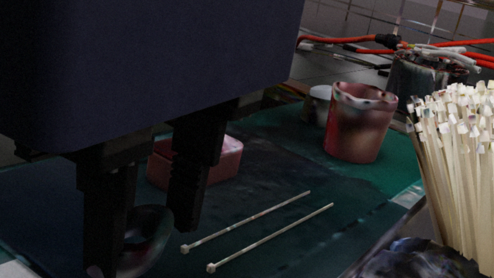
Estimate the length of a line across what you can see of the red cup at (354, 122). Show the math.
Real size ~ 6.7 cm
Endpoints: (327, 118), (388, 127)
Apparent size = sqrt((388 - 327)**2 + (127 - 118)**2) = 62 px
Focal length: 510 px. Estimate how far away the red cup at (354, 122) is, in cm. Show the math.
Depth = focal length * real size / apparent size = 510 * 6.7 / 62 = 55.1 cm
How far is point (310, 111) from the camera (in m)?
0.65
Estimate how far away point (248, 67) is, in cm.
21.6
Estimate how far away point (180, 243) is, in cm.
36.1
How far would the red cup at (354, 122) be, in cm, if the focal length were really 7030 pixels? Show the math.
Depth = focal length * real size / apparent size = 7030 * 6.7 / 62 = 759.7 cm
